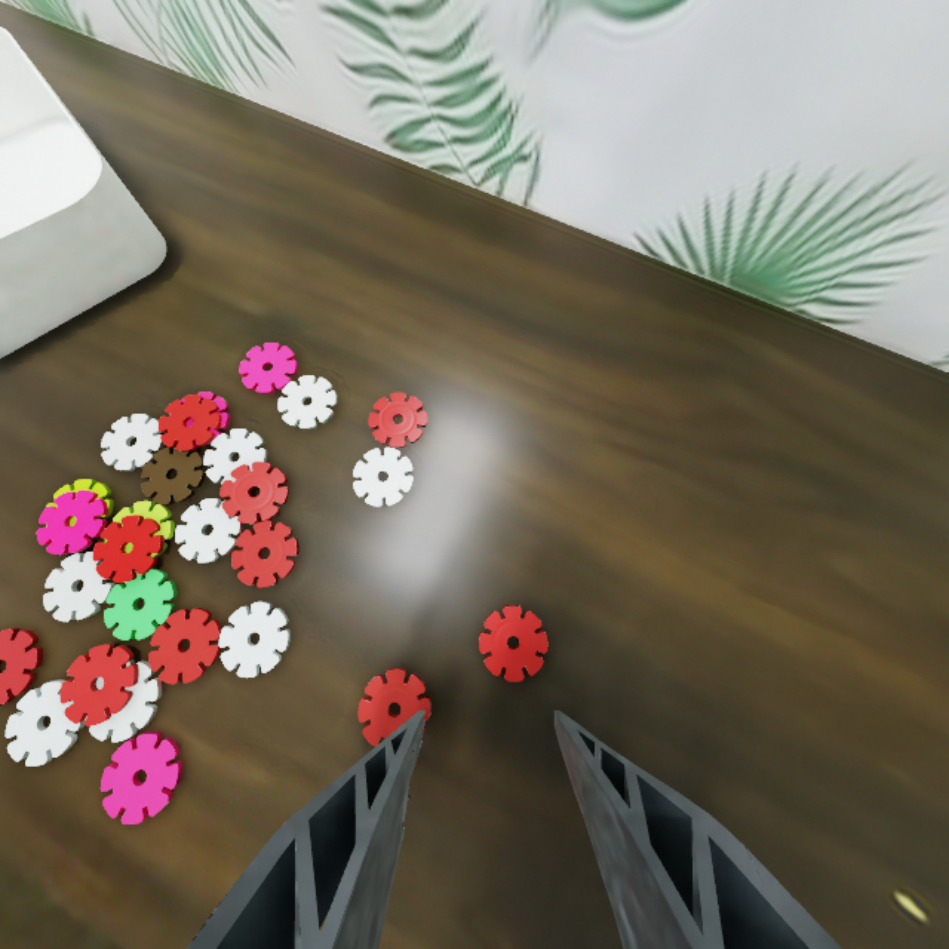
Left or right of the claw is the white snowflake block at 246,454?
left
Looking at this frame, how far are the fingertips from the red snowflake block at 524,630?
about 2.2 in
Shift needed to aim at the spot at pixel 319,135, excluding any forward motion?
left: 4.6 in; up: 12.6 in
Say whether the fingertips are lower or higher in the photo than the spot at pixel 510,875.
higher
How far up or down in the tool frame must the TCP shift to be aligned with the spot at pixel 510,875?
down: 3.7 in
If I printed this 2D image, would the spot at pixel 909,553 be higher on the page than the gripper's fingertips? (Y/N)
Y
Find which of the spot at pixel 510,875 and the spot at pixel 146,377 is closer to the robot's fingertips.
the spot at pixel 510,875
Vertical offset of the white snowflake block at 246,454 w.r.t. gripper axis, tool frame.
up: 3.3 in
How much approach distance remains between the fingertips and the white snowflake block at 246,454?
about 2.7 in
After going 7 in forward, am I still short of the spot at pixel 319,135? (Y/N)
N
